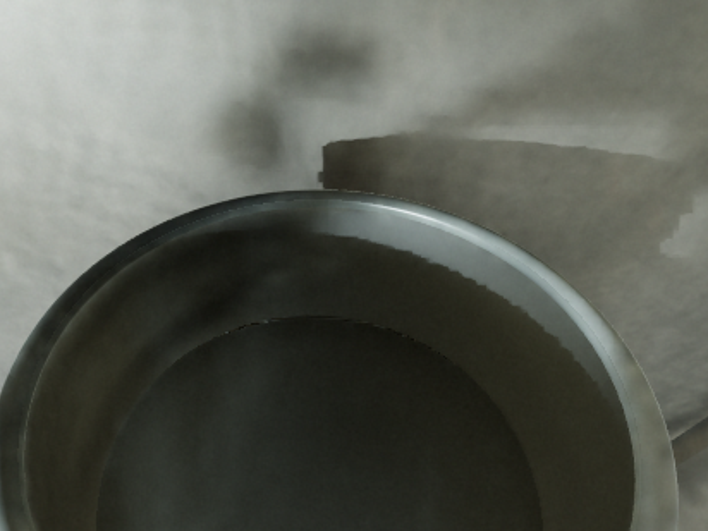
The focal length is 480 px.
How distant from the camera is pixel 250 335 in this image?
0.087 metres

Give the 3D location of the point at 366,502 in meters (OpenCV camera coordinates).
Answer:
(0.003, 0.066, 0.133)

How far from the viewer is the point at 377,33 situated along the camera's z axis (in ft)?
0.242

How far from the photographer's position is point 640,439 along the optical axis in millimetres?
40

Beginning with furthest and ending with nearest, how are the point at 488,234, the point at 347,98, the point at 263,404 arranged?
1. the point at 263,404
2. the point at 347,98
3. the point at 488,234

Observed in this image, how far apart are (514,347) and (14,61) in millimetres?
86

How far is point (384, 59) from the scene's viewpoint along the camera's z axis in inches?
3.01

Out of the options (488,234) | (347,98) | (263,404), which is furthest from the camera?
(263,404)

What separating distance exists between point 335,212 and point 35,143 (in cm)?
6.0

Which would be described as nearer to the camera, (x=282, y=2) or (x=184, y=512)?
(x=282, y=2)

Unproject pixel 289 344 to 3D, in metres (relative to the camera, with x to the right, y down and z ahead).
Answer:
(-0.013, 0.015, 0.092)

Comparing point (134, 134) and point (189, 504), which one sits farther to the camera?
point (189, 504)

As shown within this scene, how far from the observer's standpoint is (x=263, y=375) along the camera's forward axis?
96 mm

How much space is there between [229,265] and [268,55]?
3.4cm

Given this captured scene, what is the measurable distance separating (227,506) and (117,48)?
0.357ft

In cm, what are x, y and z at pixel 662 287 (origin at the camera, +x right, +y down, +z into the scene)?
(6.6, 0.5, 11.2)

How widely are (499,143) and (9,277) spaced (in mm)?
108

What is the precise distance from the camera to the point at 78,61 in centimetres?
7.3

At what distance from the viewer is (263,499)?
133 millimetres

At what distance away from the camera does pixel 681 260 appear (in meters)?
0.107

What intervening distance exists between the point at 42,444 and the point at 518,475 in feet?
0.218

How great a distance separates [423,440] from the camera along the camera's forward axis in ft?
0.329

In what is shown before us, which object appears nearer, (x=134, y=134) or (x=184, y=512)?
(x=134, y=134)
